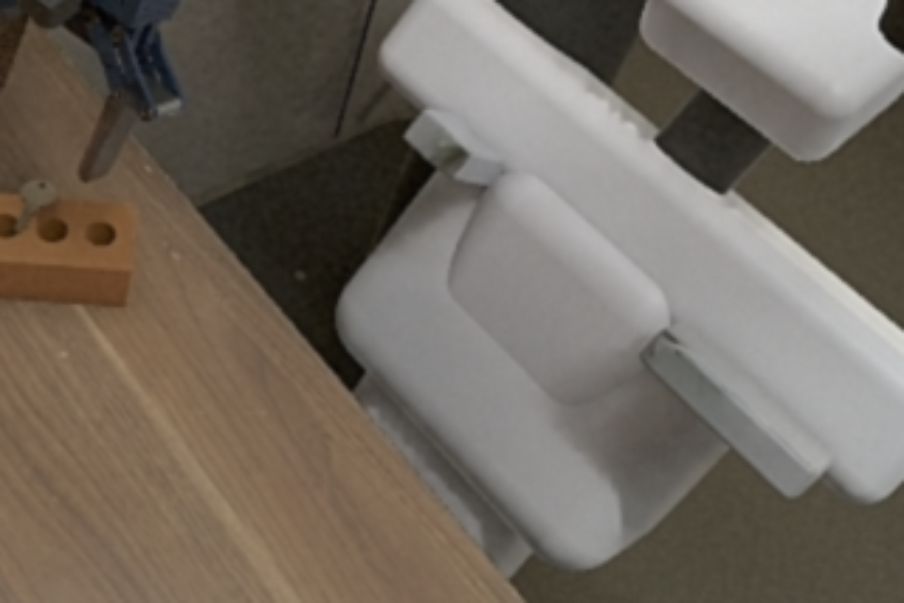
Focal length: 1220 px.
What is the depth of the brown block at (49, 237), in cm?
73.9
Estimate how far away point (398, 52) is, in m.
1.042
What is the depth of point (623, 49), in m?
1.096
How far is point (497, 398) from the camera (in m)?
0.991
